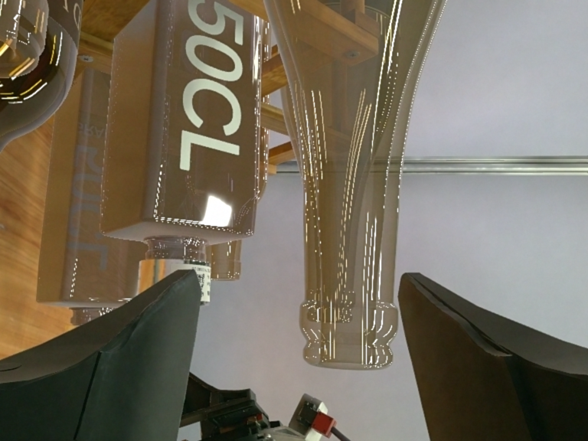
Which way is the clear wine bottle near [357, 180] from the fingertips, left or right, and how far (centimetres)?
1.9 centimetres right
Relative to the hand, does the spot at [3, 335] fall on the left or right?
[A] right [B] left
[B]
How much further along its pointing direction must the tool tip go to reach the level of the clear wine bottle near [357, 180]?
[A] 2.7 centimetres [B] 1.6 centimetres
[A]
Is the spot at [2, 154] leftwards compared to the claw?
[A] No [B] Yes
[B]
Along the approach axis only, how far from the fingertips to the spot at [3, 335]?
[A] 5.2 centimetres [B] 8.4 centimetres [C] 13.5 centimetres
[B]
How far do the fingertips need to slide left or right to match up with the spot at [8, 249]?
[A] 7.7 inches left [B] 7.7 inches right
[A]
